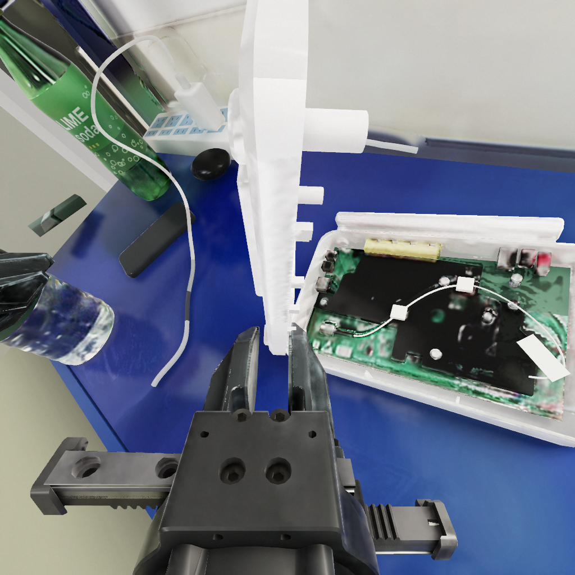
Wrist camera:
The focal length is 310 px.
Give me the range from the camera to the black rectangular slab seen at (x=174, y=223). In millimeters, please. 398
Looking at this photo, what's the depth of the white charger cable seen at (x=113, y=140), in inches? 13.5
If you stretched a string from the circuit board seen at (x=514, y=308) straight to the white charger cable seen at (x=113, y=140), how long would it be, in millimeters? 405
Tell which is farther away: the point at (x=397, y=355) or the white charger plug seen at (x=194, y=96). white charger plug seen at (x=194, y=96)
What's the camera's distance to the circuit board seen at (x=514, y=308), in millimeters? 193
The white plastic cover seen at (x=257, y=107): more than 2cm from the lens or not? yes
